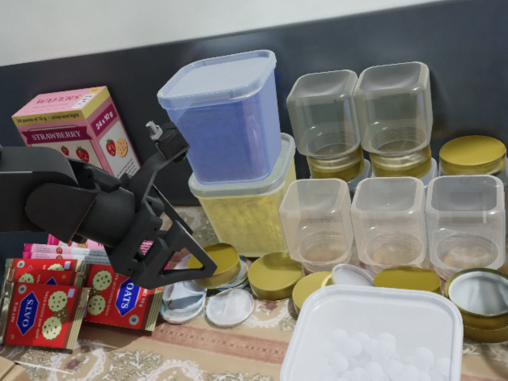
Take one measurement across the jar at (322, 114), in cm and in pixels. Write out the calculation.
Real span ≈ 8.7 cm
Edge pixels: (321, 72), (324, 159)
Span in pixels = sqrt((324 - 321)^2 + (159 - 72)^2) = 87 px
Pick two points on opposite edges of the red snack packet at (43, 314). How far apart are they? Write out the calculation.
Real span ≈ 7.0 cm
Edge pixels: (40, 346), (46, 284)
Span in pixels = sqrt((46 - 40)^2 + (346 - 284)^2) = 62 px
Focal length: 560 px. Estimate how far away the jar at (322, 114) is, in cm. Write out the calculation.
Distance = focal length * real span / span in pixels = 560 * 8.7 / 87 = 56.0 cm
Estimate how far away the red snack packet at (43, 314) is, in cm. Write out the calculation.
Distance = focal length * real span / span in pixels = 560 * 7.0 / 62 = 63.2 cm
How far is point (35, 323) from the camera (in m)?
0.61
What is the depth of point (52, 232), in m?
0.48
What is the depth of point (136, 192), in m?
0.52
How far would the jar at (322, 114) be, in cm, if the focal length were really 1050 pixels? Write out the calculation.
Distance = focal length * real span / span in pixels = 1050 * 8.7 / 87 = 105.0 cm
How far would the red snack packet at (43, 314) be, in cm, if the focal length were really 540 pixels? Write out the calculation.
Distance = focal length * real span / span in pixels = 540 * 7.0 / 62 = 61.0 cm
